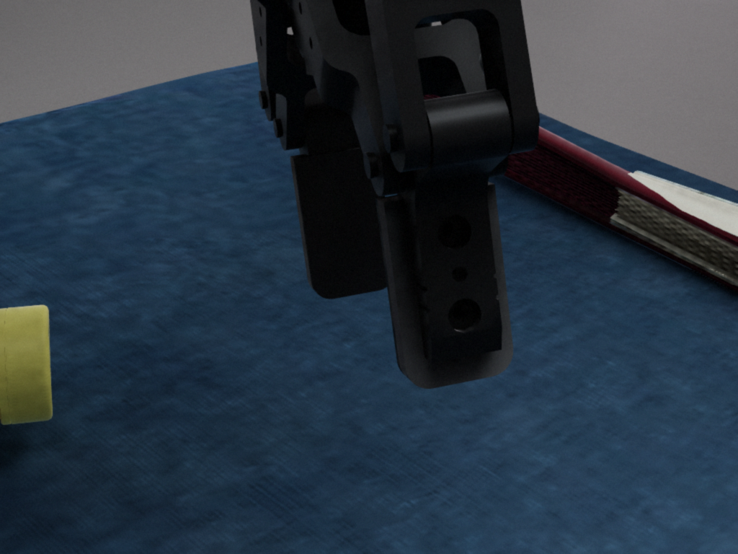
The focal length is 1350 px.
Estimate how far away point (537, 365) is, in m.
0.526
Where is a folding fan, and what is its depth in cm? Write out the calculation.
Position in the image: (644, 207)
Opposite edges: (617, 233), (647, 173)
Span in the image = sqrt((647 - 617)^2 + (233 - 173)^2) = 67 px
True span: about 3.1 cm
Depth = focal length * true span / span in the image = 1350 * 3.1 / 67 = 62.5 cm
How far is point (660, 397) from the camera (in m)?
0.508
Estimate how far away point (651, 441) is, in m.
0.483
